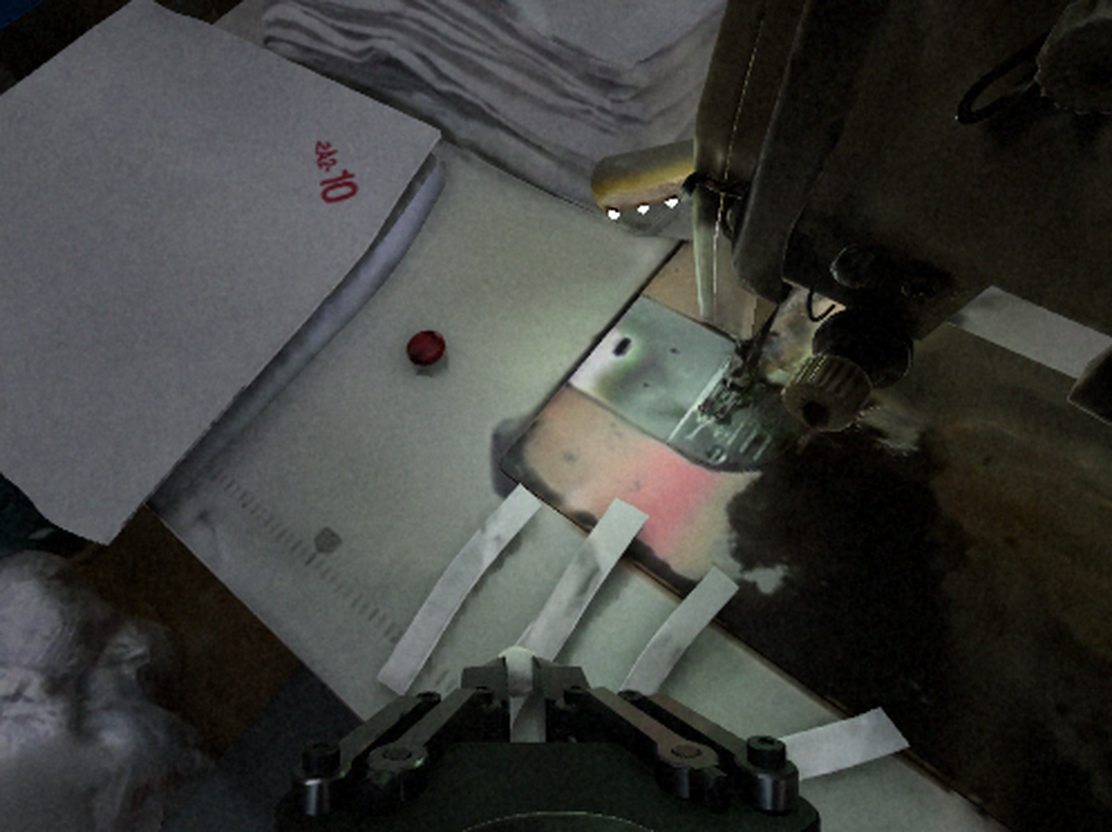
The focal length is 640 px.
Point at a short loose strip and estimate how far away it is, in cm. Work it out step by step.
Position in the image: (432, 616)
Edges: (387, 685), (528, 490)
Size in the image = sqrt((528 - 387)**2 + (685 - 490)**2) = 241 px
Physical size ~ 9.8 cm
Distance = focal length * physical size / size in the image = 640 * 9.8 / 241 = 26.0 cm
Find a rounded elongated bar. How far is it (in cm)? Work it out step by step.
Position in the image: (641, 171)
Edges: (638, 150), (650, 205)
Size in the image = sqrt((650 - 638)**2 + (205 - 150)**2) = 56 px
Physical size ~ 1.9 cm
Distance = focal length * physical size / size in the image = 640 * 1.9 / 56 = 21.7 cm
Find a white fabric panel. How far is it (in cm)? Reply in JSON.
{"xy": [79, 220], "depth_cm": 38.2}
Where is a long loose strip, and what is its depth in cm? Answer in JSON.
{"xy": [582, 580], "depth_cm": 25.8}
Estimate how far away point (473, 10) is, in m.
0.352
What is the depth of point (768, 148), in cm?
11.4
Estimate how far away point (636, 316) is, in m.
0.318
